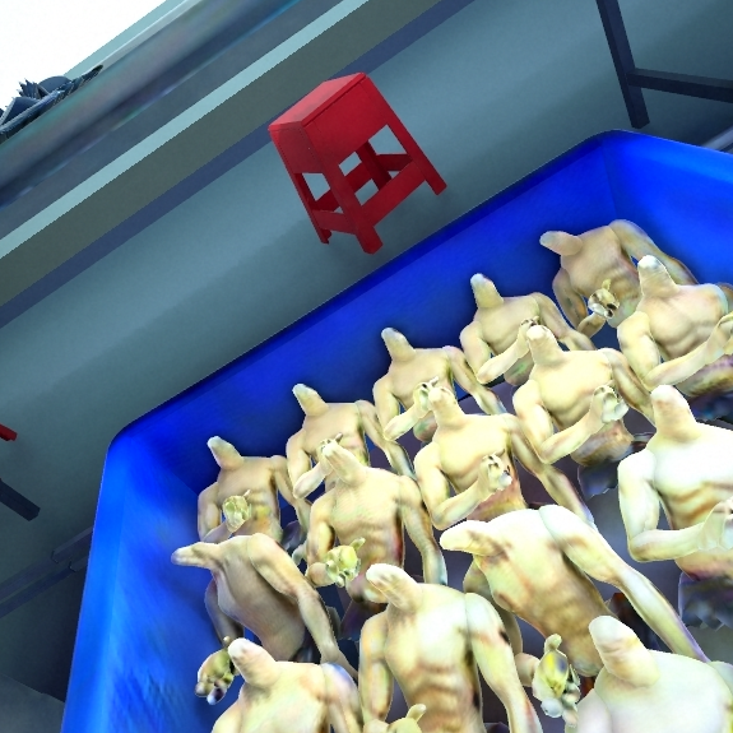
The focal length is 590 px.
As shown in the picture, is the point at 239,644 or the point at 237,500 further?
the point at 237,500

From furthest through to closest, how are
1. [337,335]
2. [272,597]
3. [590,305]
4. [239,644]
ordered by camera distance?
[337,335] → [590,305] → [272,597] → [239,644]

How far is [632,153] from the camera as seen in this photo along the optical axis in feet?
1.325

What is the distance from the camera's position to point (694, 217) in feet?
1.237

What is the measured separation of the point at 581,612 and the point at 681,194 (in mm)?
266

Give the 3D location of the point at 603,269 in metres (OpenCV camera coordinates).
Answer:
(0.171, -0.070, 0.425)

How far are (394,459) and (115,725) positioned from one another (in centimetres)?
22.5

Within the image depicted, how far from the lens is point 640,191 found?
41.7 centimetres

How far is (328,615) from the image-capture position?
338mm

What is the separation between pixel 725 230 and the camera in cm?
35.6

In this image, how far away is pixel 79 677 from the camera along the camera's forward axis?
11.04 inches

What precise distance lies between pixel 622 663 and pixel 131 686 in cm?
22.3

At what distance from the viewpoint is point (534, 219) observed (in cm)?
44.6

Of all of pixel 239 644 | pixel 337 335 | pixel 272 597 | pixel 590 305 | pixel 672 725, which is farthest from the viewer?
pixel 337 335

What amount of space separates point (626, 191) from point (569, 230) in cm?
4.7

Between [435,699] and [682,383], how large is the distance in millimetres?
228

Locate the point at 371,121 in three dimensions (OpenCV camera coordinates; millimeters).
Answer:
(16, -770, 1838)

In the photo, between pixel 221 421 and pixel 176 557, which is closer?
pixel 176 557

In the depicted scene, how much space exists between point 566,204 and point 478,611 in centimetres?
30.8

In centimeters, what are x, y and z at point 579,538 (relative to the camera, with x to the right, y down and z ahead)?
(9.6, 7.8, 26.9)

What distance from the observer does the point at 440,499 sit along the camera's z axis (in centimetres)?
35.0

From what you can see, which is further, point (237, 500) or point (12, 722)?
point (12, 722)

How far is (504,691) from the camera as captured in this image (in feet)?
0.869
